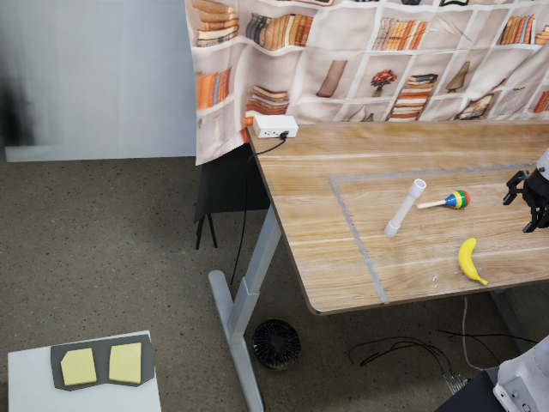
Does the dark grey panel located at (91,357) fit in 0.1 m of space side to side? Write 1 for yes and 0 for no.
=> 0
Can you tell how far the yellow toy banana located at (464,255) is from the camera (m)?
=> 1.64 m.
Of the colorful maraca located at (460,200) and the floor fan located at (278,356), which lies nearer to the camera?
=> The colorful maraca.
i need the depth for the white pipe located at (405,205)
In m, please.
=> 1.57 m.
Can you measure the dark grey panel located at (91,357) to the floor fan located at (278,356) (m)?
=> 0.78 m.
